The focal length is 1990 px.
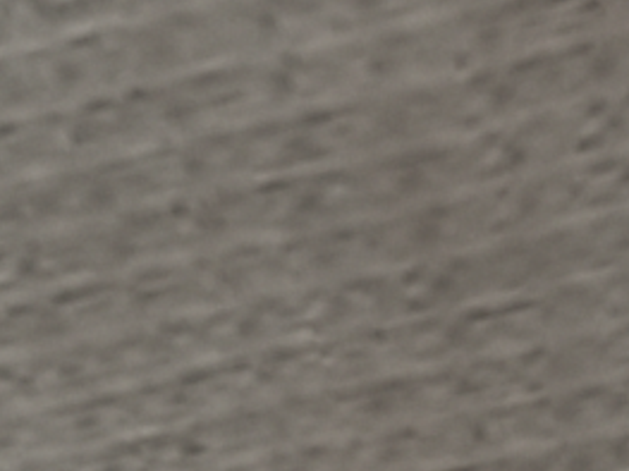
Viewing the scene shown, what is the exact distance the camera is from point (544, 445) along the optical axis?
0.251 m

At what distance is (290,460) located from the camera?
9.89 inches

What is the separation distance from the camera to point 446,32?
21.9 centimetres

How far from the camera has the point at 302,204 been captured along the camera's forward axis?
9.08 inches

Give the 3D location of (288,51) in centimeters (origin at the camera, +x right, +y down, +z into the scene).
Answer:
(-0.3, -2.0, 21.9)

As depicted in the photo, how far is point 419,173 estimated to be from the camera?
22.9cm

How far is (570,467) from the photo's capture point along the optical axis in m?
0.254

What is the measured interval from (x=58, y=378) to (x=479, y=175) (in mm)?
57

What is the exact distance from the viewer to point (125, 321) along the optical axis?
239mm

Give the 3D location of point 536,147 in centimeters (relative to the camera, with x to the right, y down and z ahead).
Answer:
(2.5, -1.0, 22.7)

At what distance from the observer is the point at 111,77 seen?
0.220 metres

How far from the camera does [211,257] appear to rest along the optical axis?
0.234 metres

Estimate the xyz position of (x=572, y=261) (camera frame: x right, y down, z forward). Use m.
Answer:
(0.030, 0.003, 0.236)
